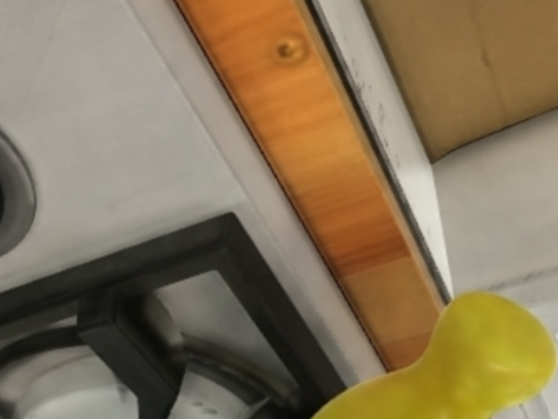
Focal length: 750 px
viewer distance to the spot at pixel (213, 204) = 6.9 in
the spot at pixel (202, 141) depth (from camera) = 6.5 in
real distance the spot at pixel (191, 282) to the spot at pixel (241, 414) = 2.0 in
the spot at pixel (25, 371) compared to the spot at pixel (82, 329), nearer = the spot at pixel (82, 329)
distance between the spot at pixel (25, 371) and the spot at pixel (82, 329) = 2.0 in
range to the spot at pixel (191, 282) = 7.5 in
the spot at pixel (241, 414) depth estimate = 8.6 in
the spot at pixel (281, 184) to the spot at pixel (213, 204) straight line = 0.8 in
